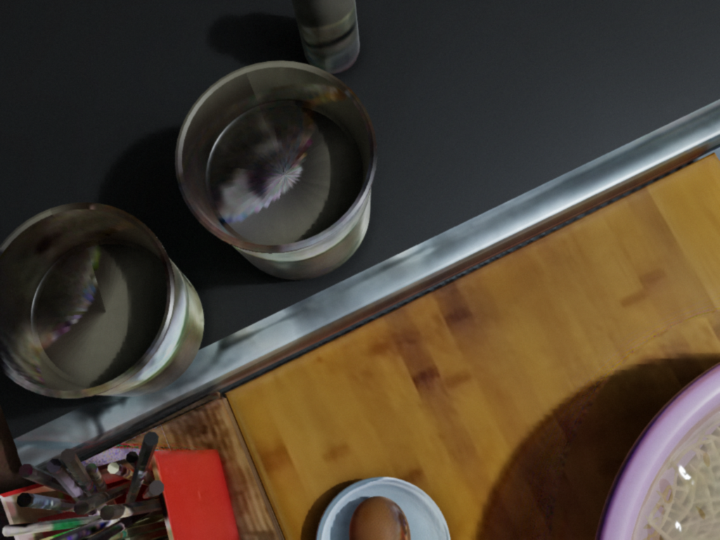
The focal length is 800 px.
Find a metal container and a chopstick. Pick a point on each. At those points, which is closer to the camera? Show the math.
Metal container: at (119, 304), depth ≈ 55.4 cm
Chopstick: at (34, 526), depth ≈ 41.3 cm
Compare the depths: 41.3 < 55.4
Answer: chopstick
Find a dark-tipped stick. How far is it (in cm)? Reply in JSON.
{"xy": [21, 501], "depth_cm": 36.1}
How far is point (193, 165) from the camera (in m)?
0.53
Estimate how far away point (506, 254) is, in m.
0.64
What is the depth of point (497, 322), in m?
0.63
